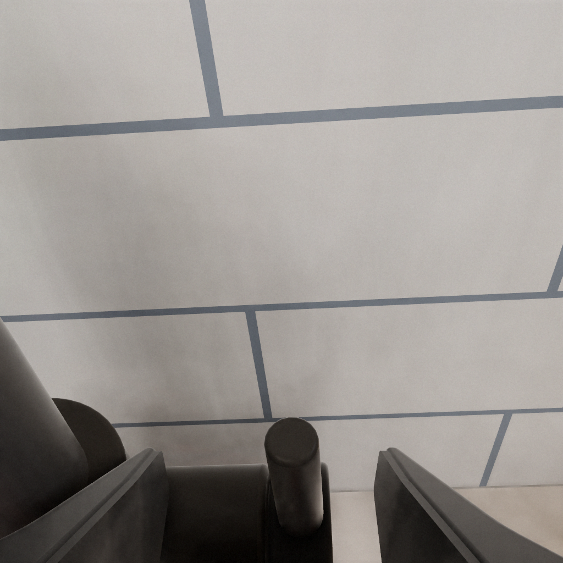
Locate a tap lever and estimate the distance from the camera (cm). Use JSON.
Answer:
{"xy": [312, 537], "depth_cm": 10.8}

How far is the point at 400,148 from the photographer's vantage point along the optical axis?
88mm

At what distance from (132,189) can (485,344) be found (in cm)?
6.8

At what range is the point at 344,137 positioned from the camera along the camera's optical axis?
87 millimetres

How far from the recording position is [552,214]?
0.10 metres

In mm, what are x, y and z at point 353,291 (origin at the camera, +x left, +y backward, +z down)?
(-12, -110, 2)

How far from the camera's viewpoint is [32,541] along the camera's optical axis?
0.206 feet

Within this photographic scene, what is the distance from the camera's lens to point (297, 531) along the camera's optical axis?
10.7cm

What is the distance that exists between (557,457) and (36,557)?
0.13 metres

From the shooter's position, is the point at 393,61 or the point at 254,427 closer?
the point at 393,61

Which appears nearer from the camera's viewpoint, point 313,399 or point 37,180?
point 37,180

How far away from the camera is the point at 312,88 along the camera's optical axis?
3.19 inches

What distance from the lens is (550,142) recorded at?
8.7 cm

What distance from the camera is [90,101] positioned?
8.3cm

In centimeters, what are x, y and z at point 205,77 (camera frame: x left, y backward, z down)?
(0.9, -8.0, -2.4)

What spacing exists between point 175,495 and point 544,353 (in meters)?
0.07

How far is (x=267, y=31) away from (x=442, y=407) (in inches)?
3.48

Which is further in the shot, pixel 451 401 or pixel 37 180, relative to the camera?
pixel 451 401
